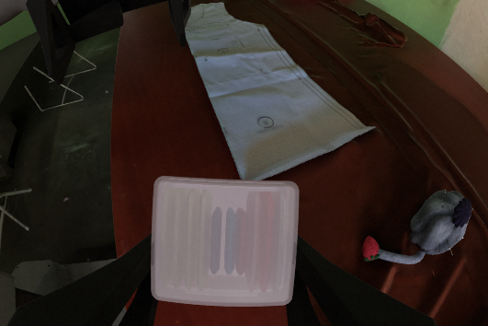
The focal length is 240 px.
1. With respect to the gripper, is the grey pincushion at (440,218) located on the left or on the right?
Right
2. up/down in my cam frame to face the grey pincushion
Down
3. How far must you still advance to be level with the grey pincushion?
2.4 inches
